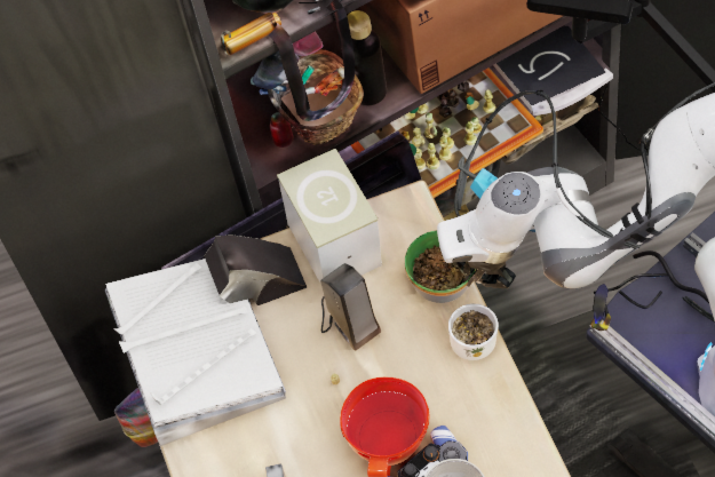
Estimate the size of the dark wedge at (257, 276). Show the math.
True span ≈ 12.5 cm
Edges: (242, 236), (267, 302)
Span in the image = √((267 − 242)² + (302 − 236)²) = 71 px
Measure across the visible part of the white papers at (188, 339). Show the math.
True span ≈ 21.8 cm
Edges: (130, 360), (254, 316)
Span in the image = √((254 − 130)² + (360 − 316)²) = 132 px
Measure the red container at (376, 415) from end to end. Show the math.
True span ≈ 14.1 cm
Edges: (365, 381), (406, 458)
Span in the image = √((406 − 365)² + (458 − 381)²) = 87 px
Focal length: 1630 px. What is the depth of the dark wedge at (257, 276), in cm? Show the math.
Depth = focal length × true span / span in the image = 1630 × 12.5 / 71 = 287.0 cm
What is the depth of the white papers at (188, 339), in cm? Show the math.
Depth = focal length × true span / span in the image = 1630 × 21.8 / 132 = 269.2 cm
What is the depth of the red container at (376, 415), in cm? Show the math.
Depth = focal length × true span / span in the image = 1630 × 14.1 / 87 = 264.2 cm
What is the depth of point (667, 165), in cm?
236.0
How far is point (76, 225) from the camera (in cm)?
310.3
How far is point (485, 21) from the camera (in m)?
3.25
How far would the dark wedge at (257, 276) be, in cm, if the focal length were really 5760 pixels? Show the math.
Depth = focal length × true span / span in the image = 5760 × 12.5 / 71 = 1014.1 cm
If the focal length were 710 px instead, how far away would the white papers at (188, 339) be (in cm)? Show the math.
Depth = focal length × true span / span in the image = 710 × 21.8 / 132 = 117.3 cm
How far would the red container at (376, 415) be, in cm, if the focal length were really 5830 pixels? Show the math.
Depth = focal length × true span / span in the image = 5830 × 14.1 / 87 = 944.9 cm
